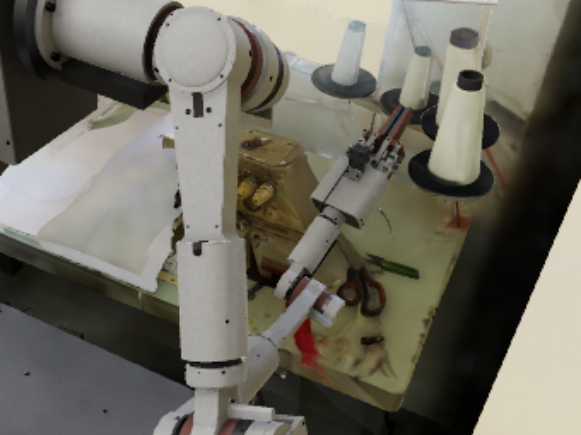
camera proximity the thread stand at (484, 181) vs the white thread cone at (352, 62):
thread stand
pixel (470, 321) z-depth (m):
1.82
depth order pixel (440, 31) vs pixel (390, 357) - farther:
pixel (440, 31)
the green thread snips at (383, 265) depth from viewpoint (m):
1.41
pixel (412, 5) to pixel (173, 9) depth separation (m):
0.64
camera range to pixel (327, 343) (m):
1.25
